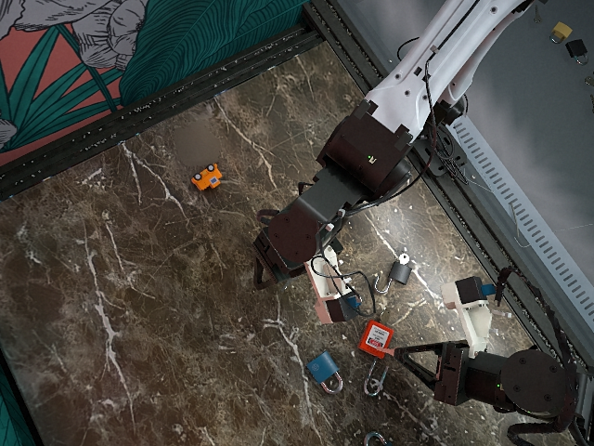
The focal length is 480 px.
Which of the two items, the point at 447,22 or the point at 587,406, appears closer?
the point at 447,22

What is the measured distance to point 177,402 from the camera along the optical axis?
70.5cm

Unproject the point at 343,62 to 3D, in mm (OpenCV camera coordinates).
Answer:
(85, -290, 871)

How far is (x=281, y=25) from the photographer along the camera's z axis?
0.922 metres

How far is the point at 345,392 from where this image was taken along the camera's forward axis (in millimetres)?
724

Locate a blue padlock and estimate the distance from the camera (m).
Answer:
(324, 371), 0.716 m

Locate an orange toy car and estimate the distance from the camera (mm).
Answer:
(209, 176), 773 mm

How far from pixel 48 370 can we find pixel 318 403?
40.1cm

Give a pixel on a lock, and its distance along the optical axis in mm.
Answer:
(574,48), 890 mm

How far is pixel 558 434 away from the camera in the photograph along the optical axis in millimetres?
728

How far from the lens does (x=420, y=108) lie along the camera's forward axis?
0.455m

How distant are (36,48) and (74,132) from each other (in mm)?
208

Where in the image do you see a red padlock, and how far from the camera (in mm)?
[373, 330], 730 mm

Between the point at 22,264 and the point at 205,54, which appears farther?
the point at 205,54

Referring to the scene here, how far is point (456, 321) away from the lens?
0.762 m

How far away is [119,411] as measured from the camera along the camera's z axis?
0.697m

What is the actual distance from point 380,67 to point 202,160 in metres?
0.364

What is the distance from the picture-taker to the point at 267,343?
735mm

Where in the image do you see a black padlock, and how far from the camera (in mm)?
(402, 269), 765 mm

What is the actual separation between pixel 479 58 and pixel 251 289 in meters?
0.456

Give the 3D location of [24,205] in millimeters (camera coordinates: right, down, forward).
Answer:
(-435, -27, 766)

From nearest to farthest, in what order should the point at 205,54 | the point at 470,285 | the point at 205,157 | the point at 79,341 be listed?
the point at 470,285, the point at 79,341, the point at 205,157, the point at 205,54
